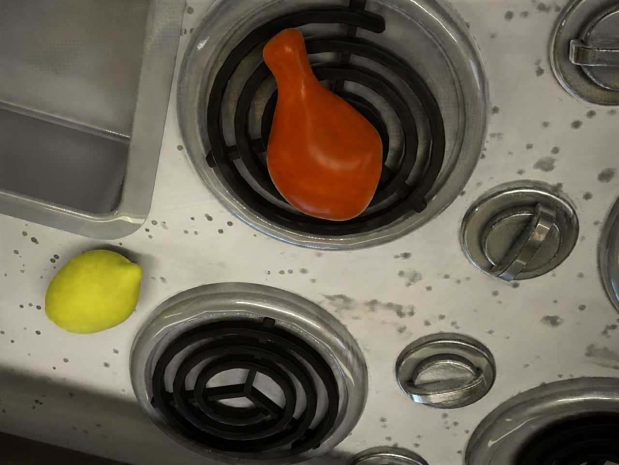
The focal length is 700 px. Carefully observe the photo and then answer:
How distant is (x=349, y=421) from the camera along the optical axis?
1.289 feet

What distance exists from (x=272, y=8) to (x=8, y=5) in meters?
0.17

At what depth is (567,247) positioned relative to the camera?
0.33 m

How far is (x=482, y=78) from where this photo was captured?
28.2 cm

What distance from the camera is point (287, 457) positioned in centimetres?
41.5

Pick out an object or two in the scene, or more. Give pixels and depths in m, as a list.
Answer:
- orange drumstick toy [331, 144]: 0.268 m
- yellow lemon [85, 307]: 0.329 m
- hob knob [523, 251]: 0.311 m

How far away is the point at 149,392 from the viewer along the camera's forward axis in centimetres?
39.7

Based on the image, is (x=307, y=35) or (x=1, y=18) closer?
(x=307, y=35)

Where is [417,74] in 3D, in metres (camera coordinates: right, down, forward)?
(0.042, -0.062, 0.275)

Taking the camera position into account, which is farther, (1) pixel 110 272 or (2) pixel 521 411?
(2) pixel 521 411

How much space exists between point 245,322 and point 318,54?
5.68 inches

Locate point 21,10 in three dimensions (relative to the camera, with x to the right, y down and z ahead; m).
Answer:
(-0.150, -0.116, 0.364)

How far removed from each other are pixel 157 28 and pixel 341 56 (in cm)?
7.9

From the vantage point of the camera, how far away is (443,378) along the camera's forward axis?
0.37 m

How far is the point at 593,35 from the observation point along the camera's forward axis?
0.874ft

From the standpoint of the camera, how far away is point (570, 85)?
0.934 ft

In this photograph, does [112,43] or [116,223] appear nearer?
[116,223]

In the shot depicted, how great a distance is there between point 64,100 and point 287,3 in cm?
17.2
